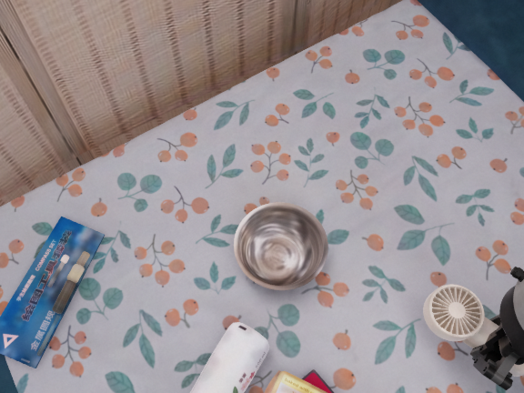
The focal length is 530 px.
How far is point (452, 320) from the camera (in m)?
0.60
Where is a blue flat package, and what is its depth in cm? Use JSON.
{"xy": [38, 317], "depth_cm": 76.3}
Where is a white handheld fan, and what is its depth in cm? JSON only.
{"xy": [445, 309], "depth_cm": 60.7}
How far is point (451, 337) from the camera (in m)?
0.60
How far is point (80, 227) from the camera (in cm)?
82.2
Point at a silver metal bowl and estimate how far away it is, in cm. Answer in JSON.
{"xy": [299, 245], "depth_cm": 78.7}
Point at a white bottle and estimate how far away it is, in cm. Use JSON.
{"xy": [235, 359], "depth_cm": 66.4}
